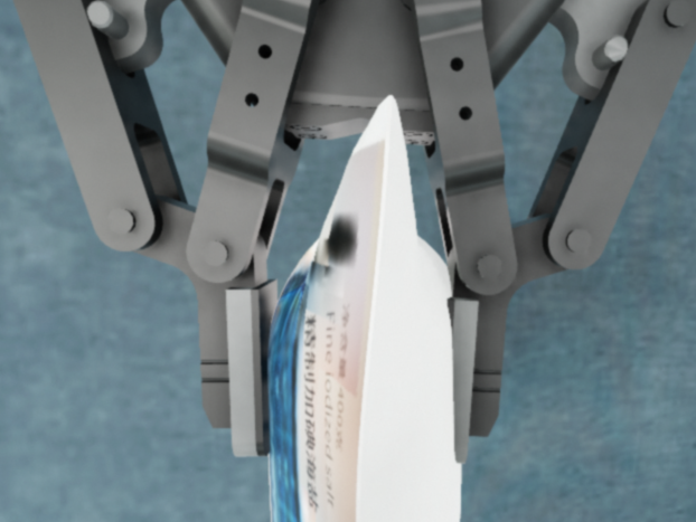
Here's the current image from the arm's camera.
The z-distance from the camera to the surface at (x=454, y=281) is 125 millimetres.
The Euclidean distance from the surface at (x=554, y=372) to the surface at (x=454, y=281) measures 221 millimetres.
Ranking the surface at (x=535, y=203) and the surface at (x=554, y=372) by depth, the farther comes out as the surface at (x=554, y=372).
Comparing the surface at (x=363, y=397) with the surface at (x=499, y=330), the object at greater depth is the surface at (x=499, y=330).
The surface at (x=419, y=448) and the surface at (x=535, y=203) are 70 millimetres apart.
From where the picture was taken, the surface at (x=419, y=448) is about 99 millimetres away.
